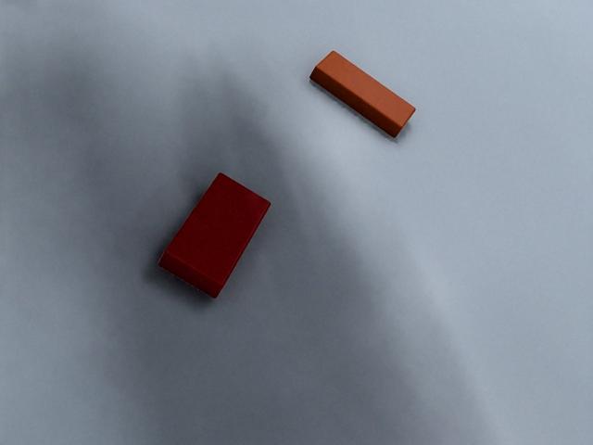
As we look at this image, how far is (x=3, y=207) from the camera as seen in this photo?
0.734ft

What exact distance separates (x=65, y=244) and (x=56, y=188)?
0.020 metres

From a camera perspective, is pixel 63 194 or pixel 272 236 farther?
pixel 272 236

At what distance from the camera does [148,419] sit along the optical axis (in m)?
0.201

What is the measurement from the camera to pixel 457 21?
0.431m

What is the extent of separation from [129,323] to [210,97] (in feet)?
0.354

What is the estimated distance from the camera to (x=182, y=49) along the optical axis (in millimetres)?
308

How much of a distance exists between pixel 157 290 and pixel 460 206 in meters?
0.140

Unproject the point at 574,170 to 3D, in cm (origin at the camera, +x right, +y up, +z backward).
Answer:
(12.9, 2.4, -38.0)

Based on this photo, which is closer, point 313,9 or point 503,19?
point 313,9

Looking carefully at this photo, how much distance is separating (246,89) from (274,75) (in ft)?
0.063

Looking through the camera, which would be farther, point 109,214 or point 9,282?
point 109,214

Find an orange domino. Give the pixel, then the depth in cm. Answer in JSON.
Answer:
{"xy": [367, 93], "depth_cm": 33.1}

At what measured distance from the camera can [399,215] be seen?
299mm

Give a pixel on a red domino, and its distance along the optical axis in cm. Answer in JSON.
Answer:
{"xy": [206, 237], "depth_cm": 23.9}

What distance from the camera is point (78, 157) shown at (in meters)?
0.248

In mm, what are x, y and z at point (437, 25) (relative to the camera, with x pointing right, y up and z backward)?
(72, 101, -418)

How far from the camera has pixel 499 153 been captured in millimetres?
360

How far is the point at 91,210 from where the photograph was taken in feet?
0.776
